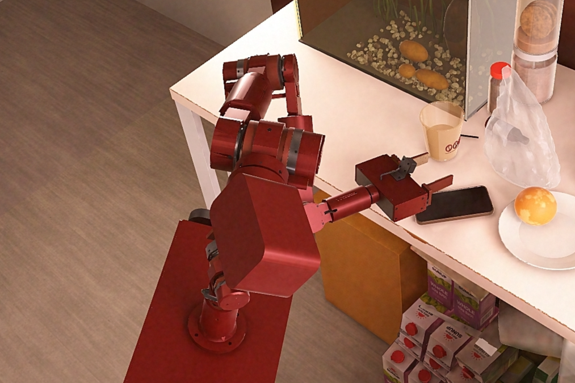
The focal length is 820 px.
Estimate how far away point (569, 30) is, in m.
1.822
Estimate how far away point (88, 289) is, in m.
2.712
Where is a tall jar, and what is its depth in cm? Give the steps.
Location: (533, 34)
Opposite edges: (515, 15), (561, 18)
Span in the image = sqrt((561 - 515)**2 + (18 - 15)**2) = 46 px
Actual span ~ 8.9 cm
Depth = focal length * actual span / span in the image = 820 * 8.9 / 46 = 158.7 cm
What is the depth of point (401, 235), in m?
1.641
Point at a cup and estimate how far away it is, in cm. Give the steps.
Location: (448, 130)
Opposite edges: (441, 101), (441, 161)
Span in the image = 161 - 101 = 60 px
Actual span ~ 12.6 cm
Depth = focal length * actual span / span in the image = 820 * 12.6 / 60 = 172.2 cm
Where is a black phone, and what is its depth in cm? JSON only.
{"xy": [474, 197], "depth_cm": 163.6}
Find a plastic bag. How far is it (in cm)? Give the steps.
Location: (523, 138)
Opposite edges: (484, 140), (546, 121)
Span in the image = sqrt((546 - 484)**2 + (140 - 121)**2) = 65 px
Actual span ~ 13.5 cm
Depth = focal length * actual span / span in the image = 820 * 13.5 / 65 = 170.3 cm
